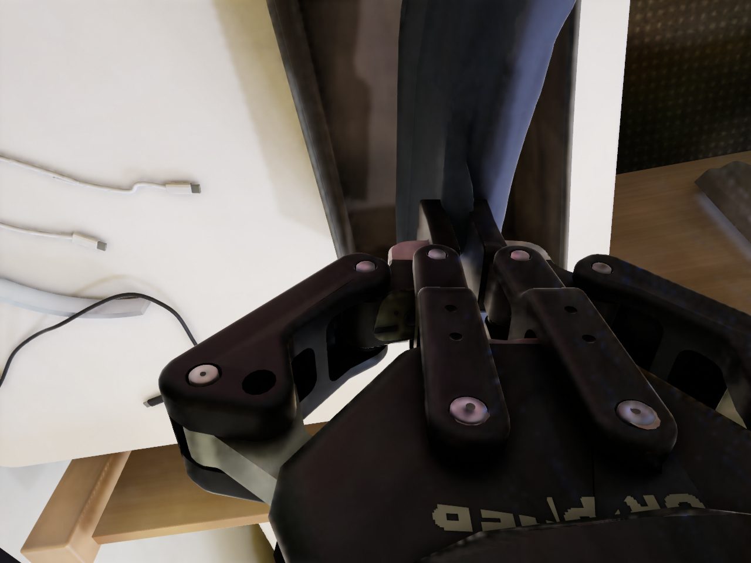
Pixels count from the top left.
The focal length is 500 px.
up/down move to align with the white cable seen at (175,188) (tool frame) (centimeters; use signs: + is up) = -8
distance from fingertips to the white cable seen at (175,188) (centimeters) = 31
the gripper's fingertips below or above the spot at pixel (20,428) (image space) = above
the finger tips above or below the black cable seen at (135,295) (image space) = above
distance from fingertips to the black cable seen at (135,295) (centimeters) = 36
